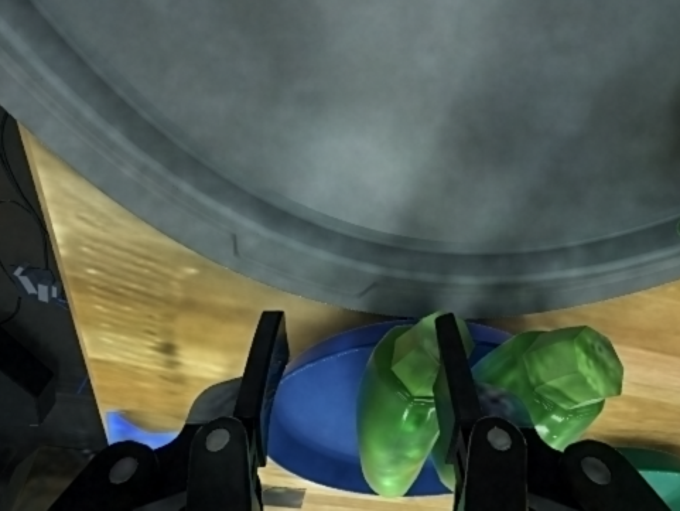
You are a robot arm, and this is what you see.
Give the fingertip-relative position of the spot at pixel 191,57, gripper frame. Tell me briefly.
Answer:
48 millimetres to the left, 81 millimetres up and 26 millimetres forward to get there.
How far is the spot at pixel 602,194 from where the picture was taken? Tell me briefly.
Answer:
I'd say 135 millimetres.
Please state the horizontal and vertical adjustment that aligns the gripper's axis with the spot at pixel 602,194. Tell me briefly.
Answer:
Shift it 89 millimetres to the right and 36 millimetres up.
